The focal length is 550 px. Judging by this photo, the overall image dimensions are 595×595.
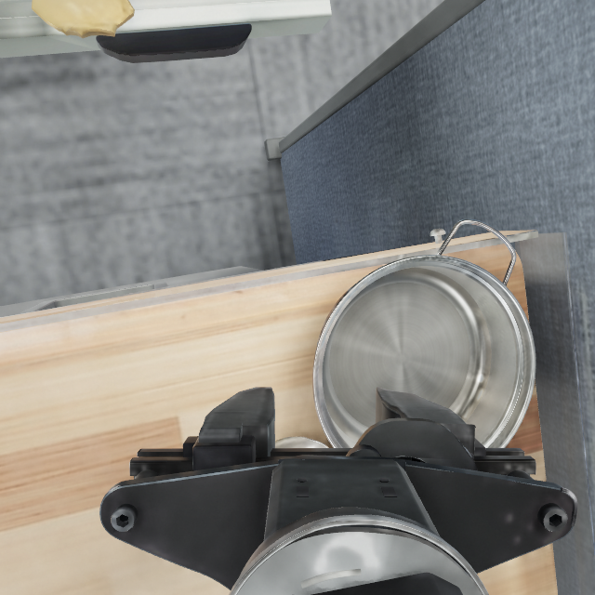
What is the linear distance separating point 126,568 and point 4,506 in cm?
5.6

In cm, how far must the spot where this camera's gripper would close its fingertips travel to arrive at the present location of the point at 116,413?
9.4

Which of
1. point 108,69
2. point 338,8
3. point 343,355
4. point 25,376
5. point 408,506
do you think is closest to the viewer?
point 408,506

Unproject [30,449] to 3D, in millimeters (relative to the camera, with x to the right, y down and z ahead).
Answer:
(-106, 60, 219)

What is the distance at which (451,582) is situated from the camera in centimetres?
7.2

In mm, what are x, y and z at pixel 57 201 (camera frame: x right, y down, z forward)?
(-333, -133, 765)

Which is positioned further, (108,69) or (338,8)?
(338,8)

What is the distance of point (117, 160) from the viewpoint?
781mm

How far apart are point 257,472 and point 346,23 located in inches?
34.07

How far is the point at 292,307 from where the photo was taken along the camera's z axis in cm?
24.1

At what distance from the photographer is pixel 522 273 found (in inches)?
10.60

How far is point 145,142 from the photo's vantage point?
2.586 feet

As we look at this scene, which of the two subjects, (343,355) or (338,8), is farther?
(338,8)

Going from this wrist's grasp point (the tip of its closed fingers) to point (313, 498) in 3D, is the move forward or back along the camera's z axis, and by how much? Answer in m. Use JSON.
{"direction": "back", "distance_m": 0.086}

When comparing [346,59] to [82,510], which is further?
[346,59]

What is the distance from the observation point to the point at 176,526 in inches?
4.64

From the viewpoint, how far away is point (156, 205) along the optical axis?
799 mm

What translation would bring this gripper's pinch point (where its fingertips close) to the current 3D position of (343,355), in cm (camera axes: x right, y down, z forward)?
(1.2, -1.5, 6.4)

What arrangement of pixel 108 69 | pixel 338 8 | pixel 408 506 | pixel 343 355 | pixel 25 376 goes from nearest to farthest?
pixel 408 506 → pixel 25 376 → pixel 343 355 → pixel 108 69 → pixel 338 8

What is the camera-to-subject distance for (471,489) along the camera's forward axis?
0.117 metres

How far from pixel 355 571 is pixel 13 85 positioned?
2.744 ft

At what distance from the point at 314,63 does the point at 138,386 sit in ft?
2.405

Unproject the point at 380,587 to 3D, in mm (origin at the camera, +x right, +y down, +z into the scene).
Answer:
(10, 36, 70)

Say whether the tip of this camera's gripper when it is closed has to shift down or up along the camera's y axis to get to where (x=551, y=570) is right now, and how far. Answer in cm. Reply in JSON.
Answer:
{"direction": "down", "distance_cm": 10.1}

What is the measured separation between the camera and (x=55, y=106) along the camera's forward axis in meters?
0.755

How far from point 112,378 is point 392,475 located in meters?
0.149
